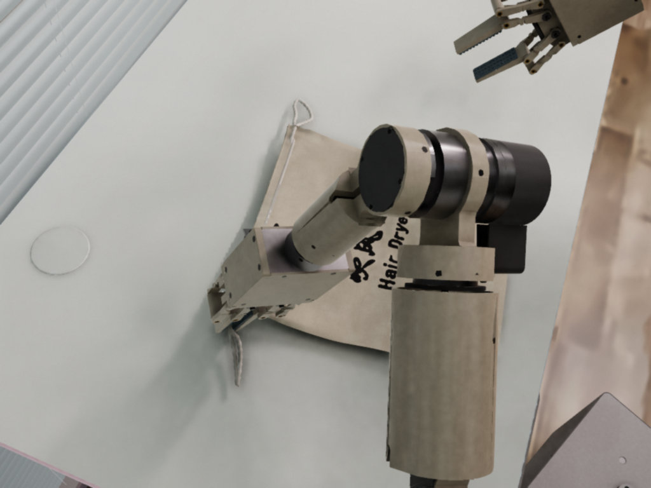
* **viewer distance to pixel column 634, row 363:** 159.0 cm
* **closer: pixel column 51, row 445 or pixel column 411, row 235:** Pixel column 51, row 445
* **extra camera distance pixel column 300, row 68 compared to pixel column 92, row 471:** 30.5 cm
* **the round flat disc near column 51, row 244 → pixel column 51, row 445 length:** 22.1 cm
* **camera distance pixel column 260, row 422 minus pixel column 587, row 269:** -107.2 cm
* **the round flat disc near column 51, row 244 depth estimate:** 72.9 cm
